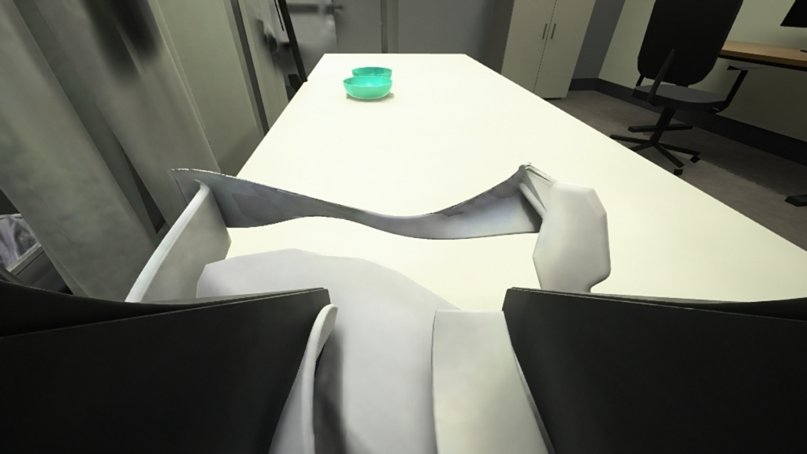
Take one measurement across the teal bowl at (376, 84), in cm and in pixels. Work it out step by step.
True size ≈ 13.8 cm
Edges: (344, 87), (391, 87)
Apparent size = 391 − 344 = 47 px
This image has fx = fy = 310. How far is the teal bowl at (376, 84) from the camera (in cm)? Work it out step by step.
Depth = focal length × true size ÷ apparent size = 310 × 13.8 ÷ 47 = 91.0 cm
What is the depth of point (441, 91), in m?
1.03
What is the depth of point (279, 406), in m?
0.06
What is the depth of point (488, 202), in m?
0.17
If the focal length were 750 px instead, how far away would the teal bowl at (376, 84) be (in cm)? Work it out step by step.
Depth = focal length × true size ÷ apparent size = 750 × 13.8 ÷ 47 = 220.2 cm
